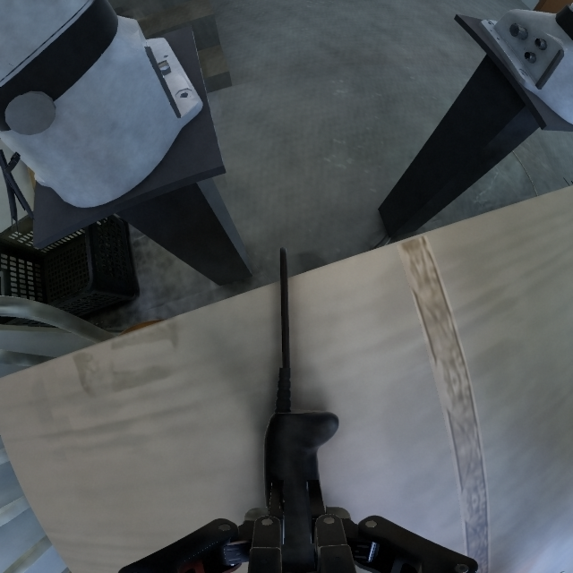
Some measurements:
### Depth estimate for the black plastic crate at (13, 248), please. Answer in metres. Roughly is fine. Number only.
0.78

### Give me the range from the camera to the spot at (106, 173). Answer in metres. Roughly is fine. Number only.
0.18

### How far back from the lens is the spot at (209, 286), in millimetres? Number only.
956

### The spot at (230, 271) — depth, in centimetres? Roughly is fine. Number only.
81

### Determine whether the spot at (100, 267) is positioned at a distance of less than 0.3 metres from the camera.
No.

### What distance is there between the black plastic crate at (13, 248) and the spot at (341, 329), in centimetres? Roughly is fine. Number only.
123

